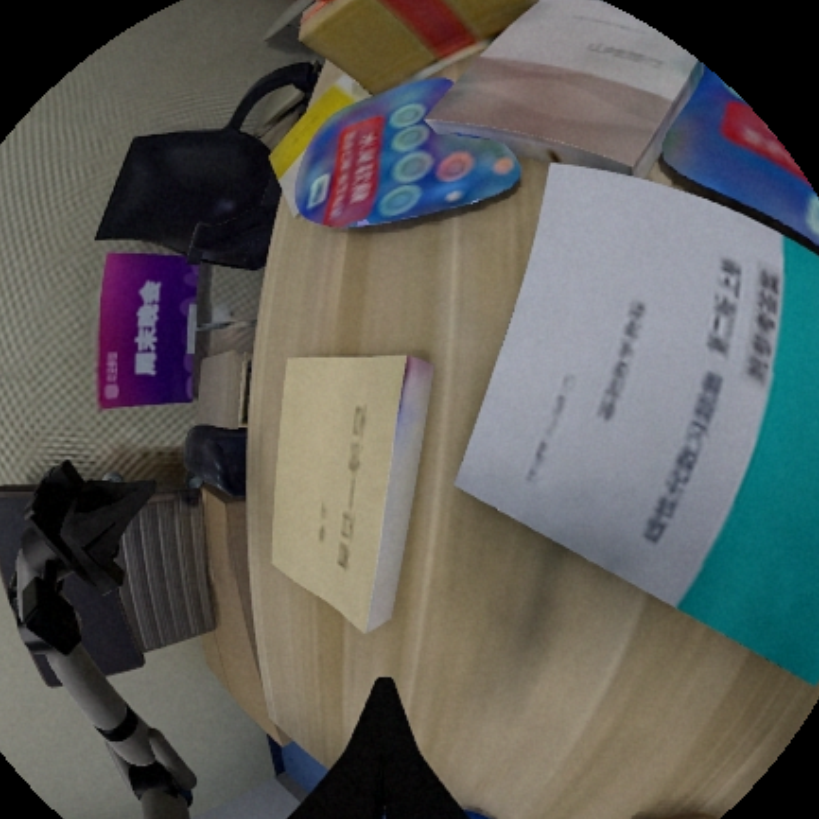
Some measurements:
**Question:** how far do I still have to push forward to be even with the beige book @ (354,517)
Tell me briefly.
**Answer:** Looks like 14.5 cm.

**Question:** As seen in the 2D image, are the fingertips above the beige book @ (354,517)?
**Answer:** No.

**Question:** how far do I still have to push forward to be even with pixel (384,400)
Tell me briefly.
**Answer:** Looks like 14.1 cm.

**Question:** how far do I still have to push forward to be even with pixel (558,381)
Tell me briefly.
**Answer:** Looks like 8.9 cm.

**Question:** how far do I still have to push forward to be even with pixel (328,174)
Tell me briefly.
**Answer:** Looks like 23.4 cm.

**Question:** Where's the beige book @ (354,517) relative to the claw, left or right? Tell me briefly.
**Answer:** Left, that's it.

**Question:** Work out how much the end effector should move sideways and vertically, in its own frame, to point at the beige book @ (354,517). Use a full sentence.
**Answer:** It's 2.3 cm to the left and 1.5 cm down in the gripper's frame.

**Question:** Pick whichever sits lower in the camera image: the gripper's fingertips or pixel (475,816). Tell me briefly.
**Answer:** Pixel (475,816) is lower in the camera image.

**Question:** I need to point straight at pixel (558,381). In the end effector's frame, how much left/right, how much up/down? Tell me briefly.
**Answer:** You'd move 8.2 cm to the right and 8.4 cm up.

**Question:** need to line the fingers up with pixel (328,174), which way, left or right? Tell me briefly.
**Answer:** My answer: left.

